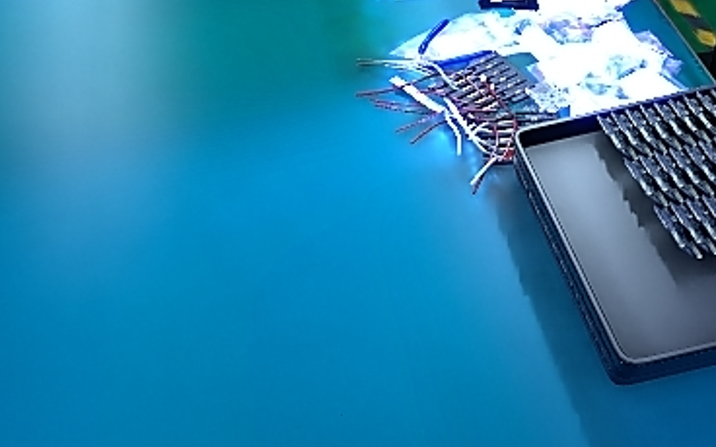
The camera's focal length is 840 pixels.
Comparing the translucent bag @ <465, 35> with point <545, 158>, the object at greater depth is the translucent bag @ <465, 35>.
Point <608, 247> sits 88.3 centimeters from the camera.
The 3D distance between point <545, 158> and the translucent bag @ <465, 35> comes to 32.5 centimeters.
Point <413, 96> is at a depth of 114.5 centimeters.
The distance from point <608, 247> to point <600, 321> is 11.1 centimeters.
